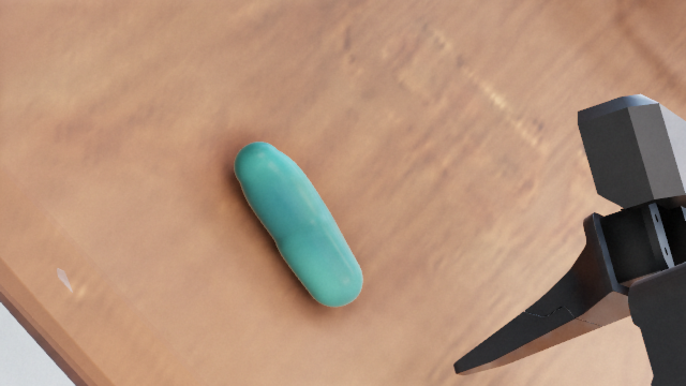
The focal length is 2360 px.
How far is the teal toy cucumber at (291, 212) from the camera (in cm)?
88.7
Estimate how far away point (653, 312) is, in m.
0.741
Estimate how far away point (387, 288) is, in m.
0.920
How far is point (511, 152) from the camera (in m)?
0.974
